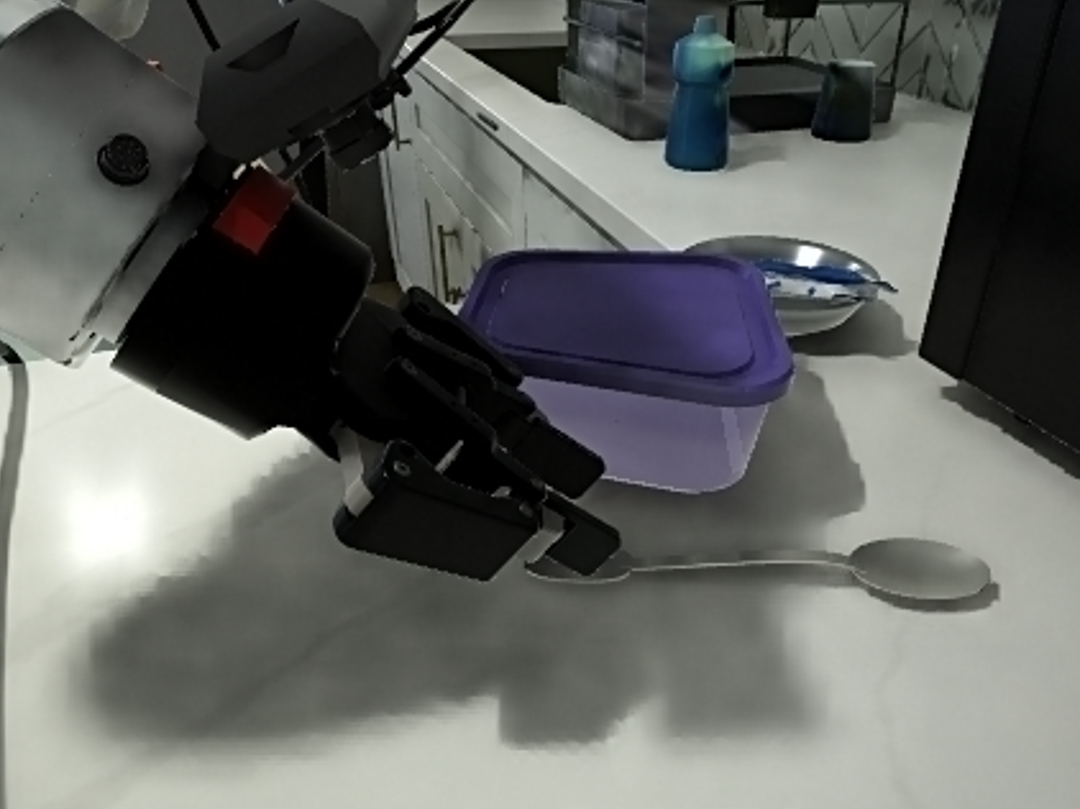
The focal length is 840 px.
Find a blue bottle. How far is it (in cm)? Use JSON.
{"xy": [707, 88], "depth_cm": 85.6}
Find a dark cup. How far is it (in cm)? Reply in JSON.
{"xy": [850, 124], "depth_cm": 101.0}
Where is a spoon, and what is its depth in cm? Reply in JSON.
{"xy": [943, 574], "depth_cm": 35.1}
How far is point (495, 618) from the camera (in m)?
0.33
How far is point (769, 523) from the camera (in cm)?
38.3
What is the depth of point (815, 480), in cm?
41.3
